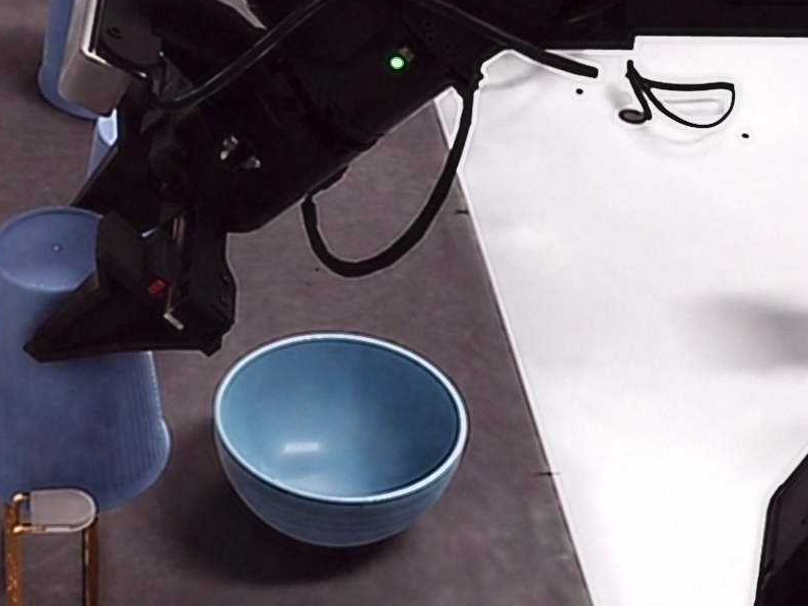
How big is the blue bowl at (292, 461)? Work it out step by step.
Actual span ≈ 11.8 cm
Opposite edges: (216, 440), (464, 440)
Span in the image = 464 - 216 = 248 px
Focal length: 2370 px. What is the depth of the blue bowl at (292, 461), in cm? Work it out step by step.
Distance = focal length * actual span / span in the image = 2370 * 11.8 / 248 = 112.8 cm
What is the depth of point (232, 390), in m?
1.137
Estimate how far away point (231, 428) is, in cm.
114.0
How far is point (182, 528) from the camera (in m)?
1.134
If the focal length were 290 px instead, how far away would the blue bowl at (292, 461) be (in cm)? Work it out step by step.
Distance = focal length * actual span / span in the image = 290 * 11.8 / 248 = 13.8 cm
